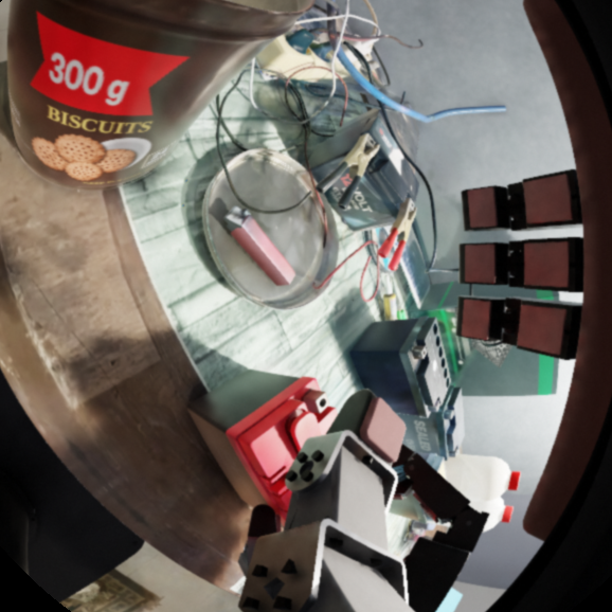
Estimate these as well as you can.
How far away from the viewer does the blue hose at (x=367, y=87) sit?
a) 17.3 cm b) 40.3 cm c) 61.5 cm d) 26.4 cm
d
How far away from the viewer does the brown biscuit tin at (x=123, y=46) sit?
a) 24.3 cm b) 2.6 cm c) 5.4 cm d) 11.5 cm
c
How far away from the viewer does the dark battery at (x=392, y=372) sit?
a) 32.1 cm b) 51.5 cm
a
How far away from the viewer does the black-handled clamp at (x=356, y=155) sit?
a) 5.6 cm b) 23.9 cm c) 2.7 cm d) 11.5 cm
b
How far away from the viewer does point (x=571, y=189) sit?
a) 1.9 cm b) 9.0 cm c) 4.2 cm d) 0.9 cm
b
